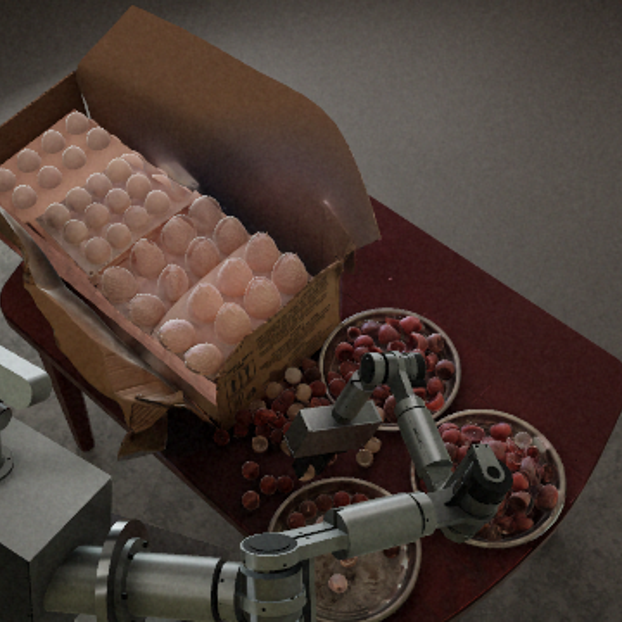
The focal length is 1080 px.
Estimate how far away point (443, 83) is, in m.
3.432
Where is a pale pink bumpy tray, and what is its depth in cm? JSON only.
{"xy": [140, 206], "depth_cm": 212.1}
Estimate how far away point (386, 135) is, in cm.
333.6
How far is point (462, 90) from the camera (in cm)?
340.9
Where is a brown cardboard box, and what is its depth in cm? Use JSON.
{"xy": [325, 222], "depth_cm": 197.4}
